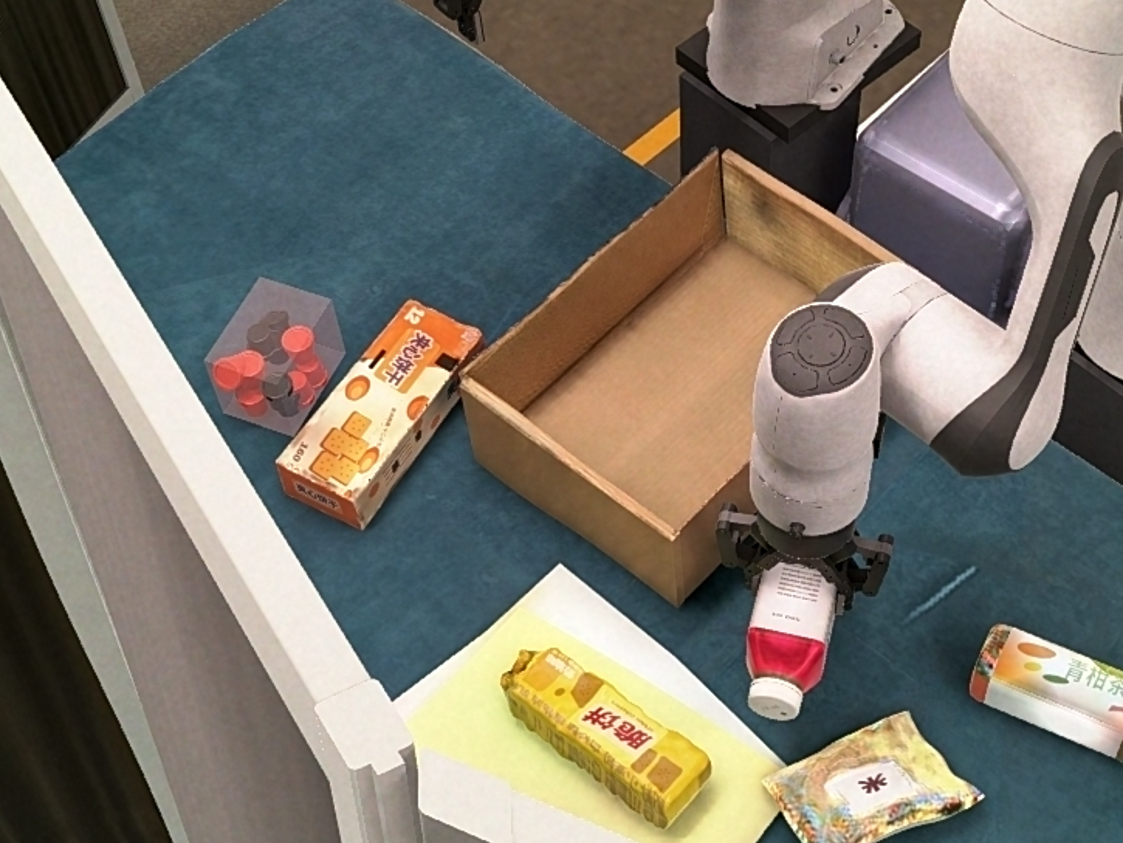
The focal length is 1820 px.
Tell me the distance from the viewpoint to the yellow biscuit pack @ <609, 724>. Reply in plain English.

I'd estimate 1.48 metres.

I'm wondering whether the translucent box @ <287, 372> is less wide than 0.08 metres. (Y/N)

N

how wide the yellow biscuit pack @ <609, 724> is? Reply in plain English.

Maybe 0.07 metres.

Work out how far the translucent box @ <287, 372> is from the bottle @ <1030, 685>. Reply in plain English.

Somewhere around 0.71 metres.

Guess the length of the yellow biscuit pack @ <609, 724>. Reply in plain English.

Maybe 0.19 metres.

